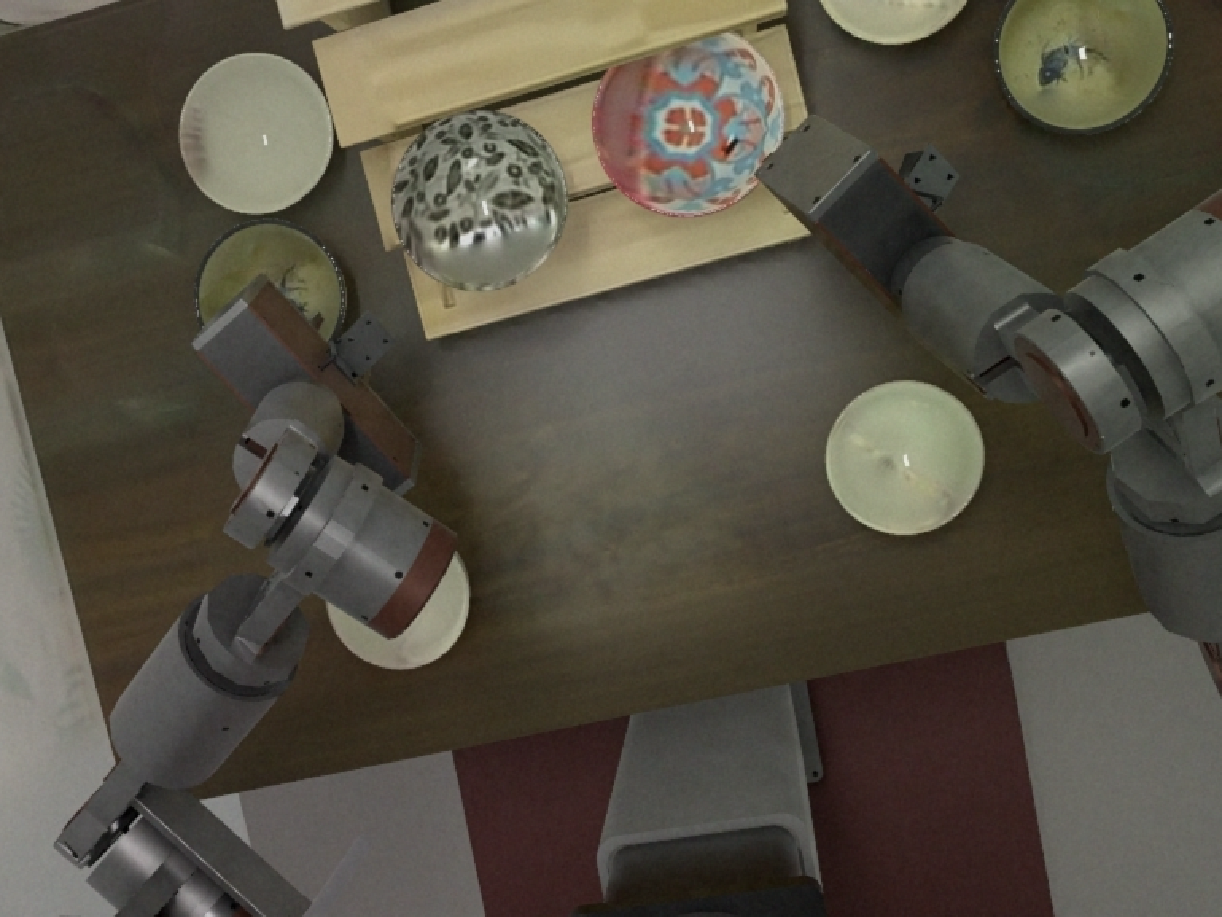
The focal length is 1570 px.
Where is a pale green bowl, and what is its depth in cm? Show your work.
Position in the image: (888, 443)
Edge pixels: (826, 457), (984, 457)
Apparent span = 984 - 826 = 158 px
Real span: about 10.7 cm
Depth = focal length * real span / apparent span = 1570 * 10.7 / 158 = 106.3 cm
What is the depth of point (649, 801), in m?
1.119
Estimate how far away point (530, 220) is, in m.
1.035
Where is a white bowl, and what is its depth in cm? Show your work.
Position in the image: (272, 118)
Edge pixels: (200, 78), (311, 189)
Apparent span = sqrt((311 - 200)^2 + (189 - 78)^2) = 157 px
Real span: about 11.1 cm
Depth = focal length * real span / apparent span = 1570 * 11.1 / 157 = 111.0 cm
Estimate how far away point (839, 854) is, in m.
1.613
